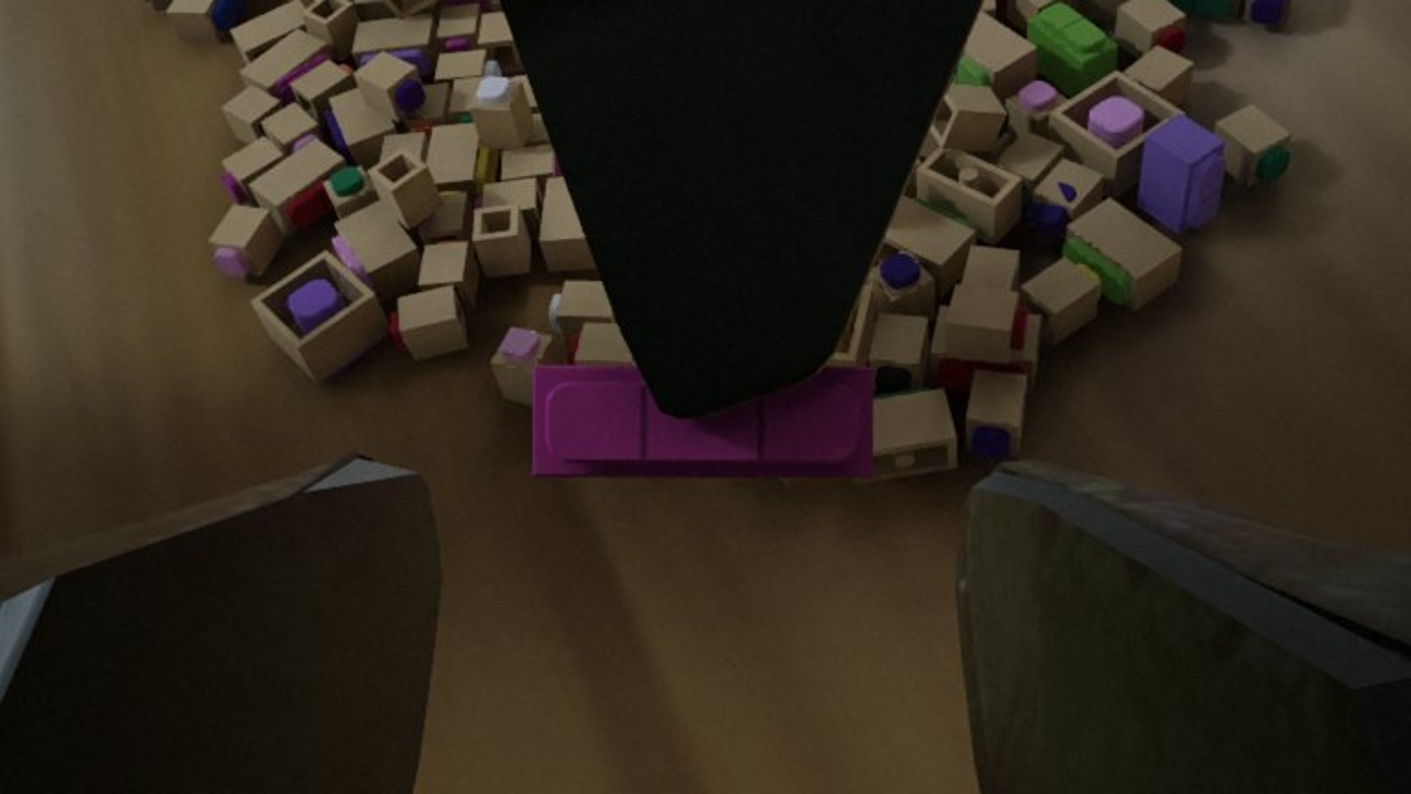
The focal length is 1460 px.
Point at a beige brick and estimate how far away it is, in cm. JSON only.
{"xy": [462, 269], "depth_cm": 25.2}
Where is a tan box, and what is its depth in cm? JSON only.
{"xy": [333, 313], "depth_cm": 24.7}
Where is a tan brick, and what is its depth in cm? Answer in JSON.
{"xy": [506, 100], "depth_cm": 26.1}
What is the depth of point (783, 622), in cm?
21.0
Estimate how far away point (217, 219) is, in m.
0.281
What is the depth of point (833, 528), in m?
0.218
